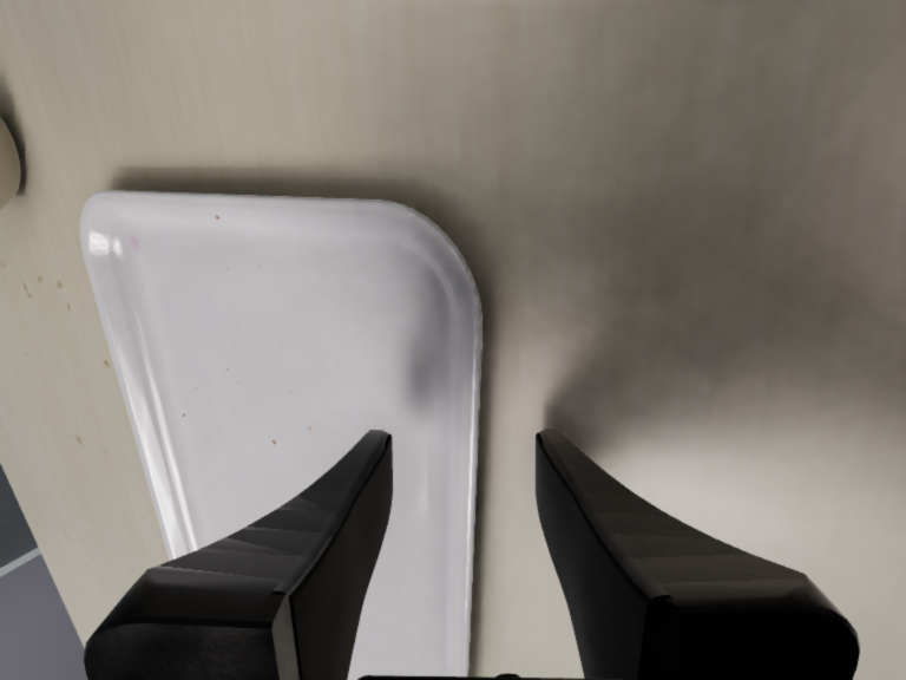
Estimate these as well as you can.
How far past the fingertips, in the pointing direction, is the surface at (458, 1)? [centimetres]
1.9 centimetres

Should the end effector go left or right so it's aligned with the surface at (185, 222)?
(a) right (b) left
(b)

Is the surface at (205, 354) positioned to the left or right of the gripper in this frame?
(a) right (b) left
(b)

in gripper-cam coordinates, is the surface at (185, 222) an up move or a down move?
(a) down (b) up
(b)

The gripper should point straight at the surface at (458, 1). How far must it move in each in-plane direction?
(a) left: 0.2 centimetres, up: 11.5 centimetres (b) left: 0.2 centimetres, down: 11.5 centimetres
(a)

Tell me the up/down offset of the surface at (205, 354) relative to the end effector's line of sight in the wrist image. [centimetres]
up: 0.4 centimetres

